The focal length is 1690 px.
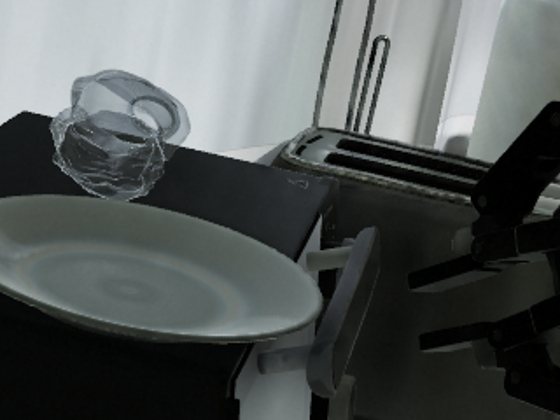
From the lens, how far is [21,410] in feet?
2.356

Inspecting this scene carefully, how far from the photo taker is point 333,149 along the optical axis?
47.00 inches

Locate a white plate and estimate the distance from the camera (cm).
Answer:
[160, 287], 77.6 cm

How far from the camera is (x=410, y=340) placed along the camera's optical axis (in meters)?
1.127

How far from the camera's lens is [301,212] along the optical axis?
3.126 feet

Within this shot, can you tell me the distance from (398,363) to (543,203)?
5.77 inches

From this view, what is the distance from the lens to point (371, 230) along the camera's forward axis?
2.995ft

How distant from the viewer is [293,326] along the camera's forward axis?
719 millimetres

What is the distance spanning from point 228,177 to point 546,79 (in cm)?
49.7

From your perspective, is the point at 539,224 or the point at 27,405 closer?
the point at 539,224

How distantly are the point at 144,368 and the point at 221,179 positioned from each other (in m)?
0.295

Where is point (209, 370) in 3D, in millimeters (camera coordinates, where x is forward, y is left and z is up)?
(706, 30, -67)

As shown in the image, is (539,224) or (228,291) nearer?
(539,224)

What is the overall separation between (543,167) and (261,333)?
0.134m

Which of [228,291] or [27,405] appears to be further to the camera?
[228,291]

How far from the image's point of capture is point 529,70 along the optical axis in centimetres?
142.0

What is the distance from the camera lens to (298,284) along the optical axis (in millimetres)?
782

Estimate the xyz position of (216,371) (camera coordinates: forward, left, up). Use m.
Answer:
(0.706, 0.027, -0.067)
